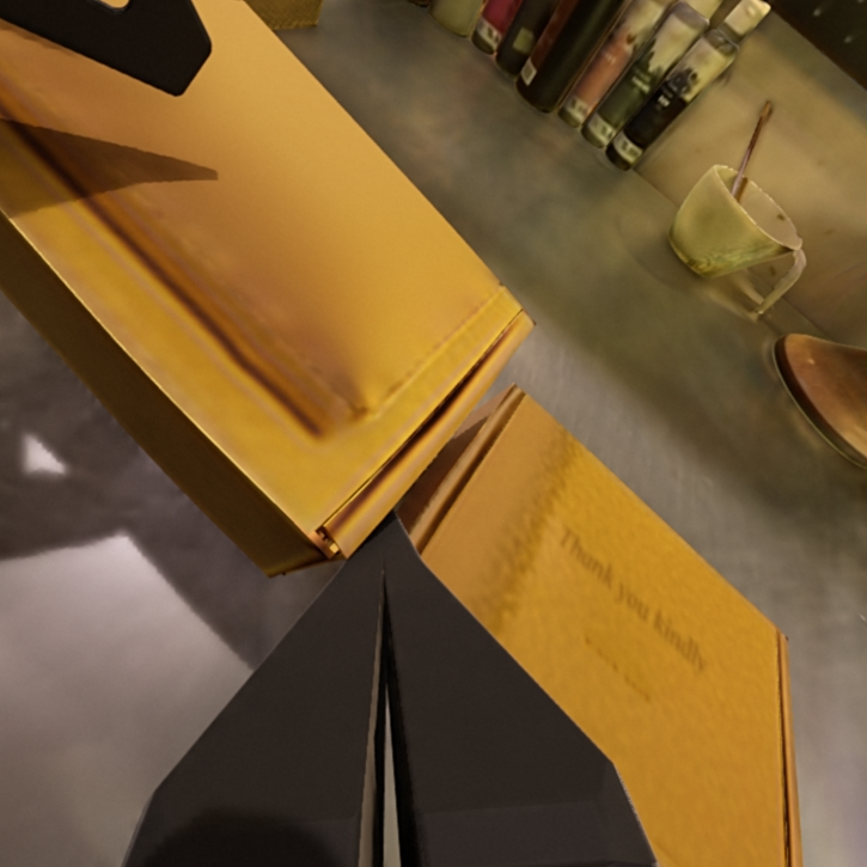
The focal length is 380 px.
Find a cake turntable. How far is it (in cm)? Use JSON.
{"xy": [862, 402], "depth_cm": 38.4}
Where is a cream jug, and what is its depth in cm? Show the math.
Position in the image: (755, 232)
Opposite edges: (687, 196), (792, 284)
Size in pixels = √((792 - 687)² + (284 - 196)²) = 137 px
Real size ≈ 14.7 cm
Distance = focal length × real size / size in pixels = 380 × 14.7 / 137 = 40.8 cm
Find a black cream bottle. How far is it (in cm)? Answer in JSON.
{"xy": [661, 115], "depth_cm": 45.6}
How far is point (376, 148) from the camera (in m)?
0.154
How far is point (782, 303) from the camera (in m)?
0.528
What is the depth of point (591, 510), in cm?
17.7
